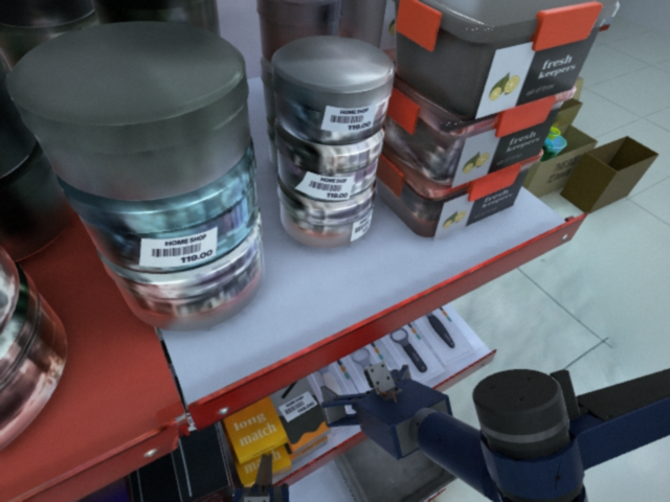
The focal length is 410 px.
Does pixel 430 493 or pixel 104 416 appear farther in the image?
pixel 430 493

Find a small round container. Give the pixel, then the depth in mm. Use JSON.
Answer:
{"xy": [336, 113], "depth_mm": 331}

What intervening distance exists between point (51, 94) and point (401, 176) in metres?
0.307

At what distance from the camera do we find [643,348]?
6.172 ft

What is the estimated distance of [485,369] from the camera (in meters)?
1.764

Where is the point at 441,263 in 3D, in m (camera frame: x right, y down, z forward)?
(0.118, 0.013, 0.459)

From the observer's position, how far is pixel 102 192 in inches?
10.04

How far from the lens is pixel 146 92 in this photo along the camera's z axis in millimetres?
235

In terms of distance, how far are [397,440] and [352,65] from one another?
1.220 feet

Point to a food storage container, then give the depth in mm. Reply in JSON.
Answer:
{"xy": [437, 151], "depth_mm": 396}

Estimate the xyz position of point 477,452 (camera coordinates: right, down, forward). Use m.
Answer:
(0.124, 0.175, 0.360)

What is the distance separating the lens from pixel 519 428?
28.3 cm

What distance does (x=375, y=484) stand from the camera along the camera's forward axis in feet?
2.875

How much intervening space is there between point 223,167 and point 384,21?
265 mm

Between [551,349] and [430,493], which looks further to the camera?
[551,349]

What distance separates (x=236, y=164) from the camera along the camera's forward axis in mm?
298

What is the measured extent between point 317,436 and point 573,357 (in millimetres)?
1659

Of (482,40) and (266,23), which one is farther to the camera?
(266,23)

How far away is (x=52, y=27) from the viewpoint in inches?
16.96
